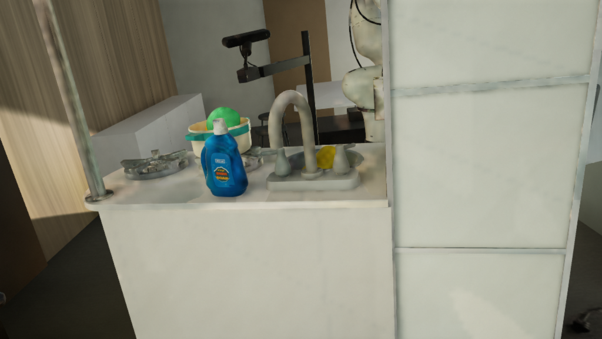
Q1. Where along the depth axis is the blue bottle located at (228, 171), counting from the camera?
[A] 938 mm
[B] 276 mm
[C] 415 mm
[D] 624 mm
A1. [D] 624 mm

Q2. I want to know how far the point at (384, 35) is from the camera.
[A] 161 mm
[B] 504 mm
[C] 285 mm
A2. [B] 504 mm

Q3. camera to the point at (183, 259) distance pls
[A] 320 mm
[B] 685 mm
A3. [B] 685 mm

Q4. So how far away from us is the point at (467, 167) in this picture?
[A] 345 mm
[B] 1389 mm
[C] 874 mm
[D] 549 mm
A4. [D] 549 mm

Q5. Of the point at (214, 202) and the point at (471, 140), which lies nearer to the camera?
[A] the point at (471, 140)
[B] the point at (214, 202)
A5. [A] the point at (471, 140)

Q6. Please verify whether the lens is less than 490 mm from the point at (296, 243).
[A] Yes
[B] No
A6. [B] No

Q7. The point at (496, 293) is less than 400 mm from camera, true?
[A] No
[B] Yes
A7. [A] No

